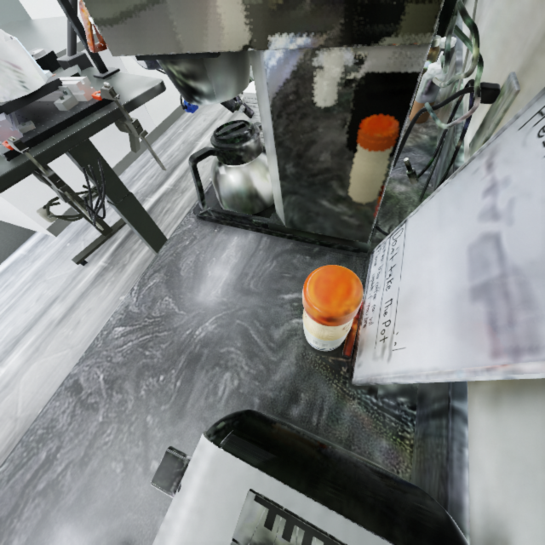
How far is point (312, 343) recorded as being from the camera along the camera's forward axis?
39.4 cm

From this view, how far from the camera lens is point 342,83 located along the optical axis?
27.6 centimetres

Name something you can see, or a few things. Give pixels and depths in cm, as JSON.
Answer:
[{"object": "bottle", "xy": [330, 335], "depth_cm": 33.5}, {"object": "silver coffee pot", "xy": [232, 181], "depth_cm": 51.8}]

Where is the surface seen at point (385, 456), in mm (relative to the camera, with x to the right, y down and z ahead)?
(158, 258, 335)

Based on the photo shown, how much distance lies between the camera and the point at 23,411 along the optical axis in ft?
4.23

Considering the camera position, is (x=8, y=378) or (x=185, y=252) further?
(x=8, y=378)

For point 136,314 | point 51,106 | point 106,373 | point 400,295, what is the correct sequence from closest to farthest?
point 400,295, point 106,373, point 136,314, point 51,106

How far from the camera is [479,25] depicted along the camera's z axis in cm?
64.0

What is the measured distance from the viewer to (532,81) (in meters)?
0.32

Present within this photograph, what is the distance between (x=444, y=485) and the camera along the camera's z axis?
0.802ft

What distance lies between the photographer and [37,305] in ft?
5.44

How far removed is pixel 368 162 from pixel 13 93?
0.85 meters

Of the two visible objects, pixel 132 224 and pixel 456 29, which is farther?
pixel 132 224

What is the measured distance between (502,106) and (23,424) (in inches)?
84.84

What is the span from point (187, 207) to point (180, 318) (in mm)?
1727

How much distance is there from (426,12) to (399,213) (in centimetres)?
39.9

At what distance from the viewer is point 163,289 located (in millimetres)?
532

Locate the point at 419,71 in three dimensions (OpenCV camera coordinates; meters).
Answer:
(0.150, -0.206, 0.245)
